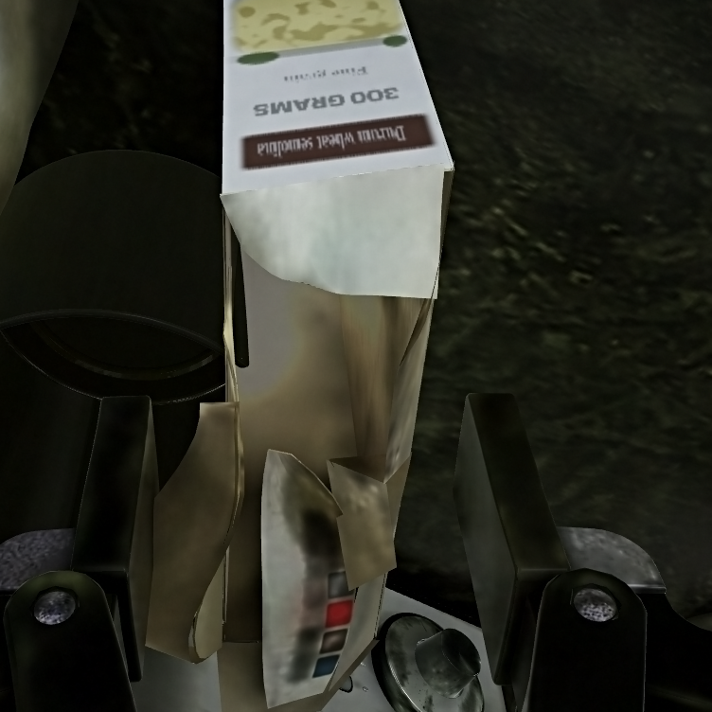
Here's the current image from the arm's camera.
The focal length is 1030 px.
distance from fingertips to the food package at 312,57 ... 5.7 cm
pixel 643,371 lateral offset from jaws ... right: 12.7 cm
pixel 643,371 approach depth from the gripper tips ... 16.4 cm
